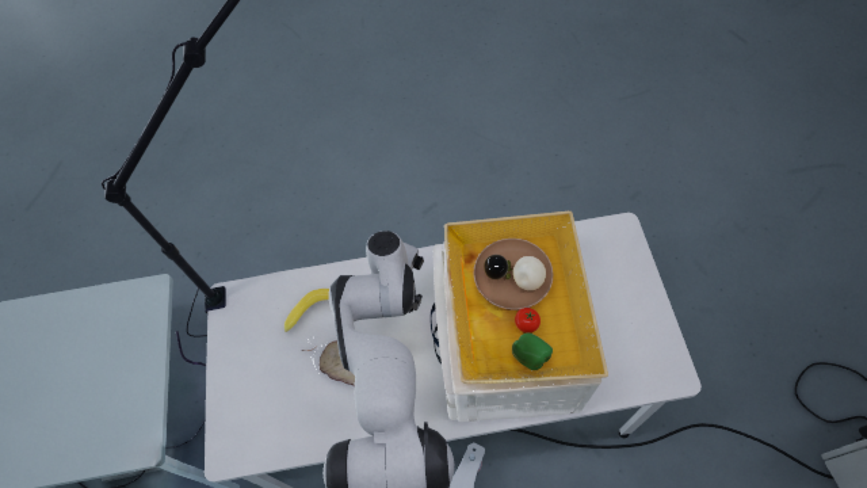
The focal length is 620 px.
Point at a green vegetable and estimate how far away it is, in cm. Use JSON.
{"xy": [533, 351], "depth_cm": 140.9}
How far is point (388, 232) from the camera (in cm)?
132.6
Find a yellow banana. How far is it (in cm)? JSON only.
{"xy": [312, 294], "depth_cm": 189.5}
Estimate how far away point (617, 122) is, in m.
3.120
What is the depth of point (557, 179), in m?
2.977
